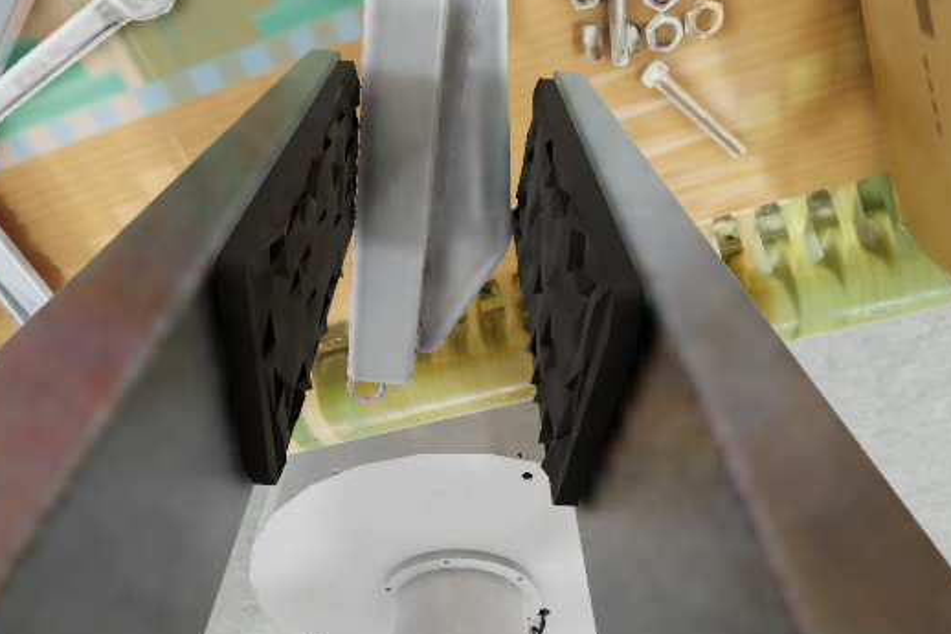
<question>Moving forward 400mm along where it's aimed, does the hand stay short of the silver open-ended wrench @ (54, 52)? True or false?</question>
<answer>False.</answer>
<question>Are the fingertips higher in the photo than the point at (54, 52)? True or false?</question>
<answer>False.</answer>
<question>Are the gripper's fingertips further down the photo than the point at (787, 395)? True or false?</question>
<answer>False.</answer>
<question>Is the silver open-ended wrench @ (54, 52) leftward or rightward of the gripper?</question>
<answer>Left.</answer>
